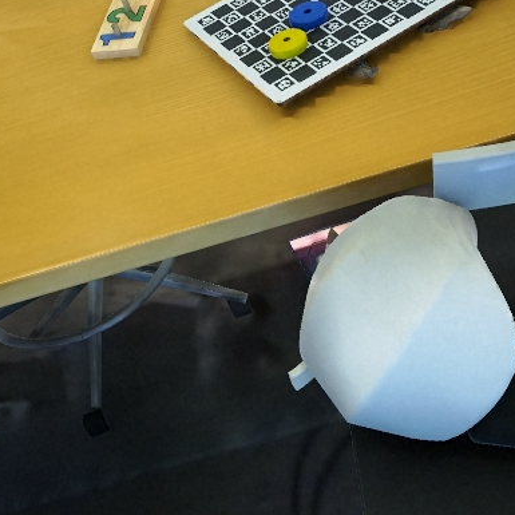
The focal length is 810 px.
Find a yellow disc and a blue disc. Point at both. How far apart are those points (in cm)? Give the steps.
Yellow disc: at (293, 48), depth ≈ 74.3 cm
Blue disc: at (301, 19), depth ≈ 77.1 cm
Difference in the image plane ≈ 3.7 cm
Depth difference = 77.1 − 74.3 = 2.8 cm
Distance = √(difference in the image plane² + depth difference²) = √(3.7² + 2.8²) = 4.6 cm
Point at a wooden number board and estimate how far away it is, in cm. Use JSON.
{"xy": [123, 32], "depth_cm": 85.0}
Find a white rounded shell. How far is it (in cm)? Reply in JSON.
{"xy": [420, 277], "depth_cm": 39.4}
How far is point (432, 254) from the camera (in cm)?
39.6
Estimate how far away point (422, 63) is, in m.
0.735
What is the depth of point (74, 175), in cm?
74.8
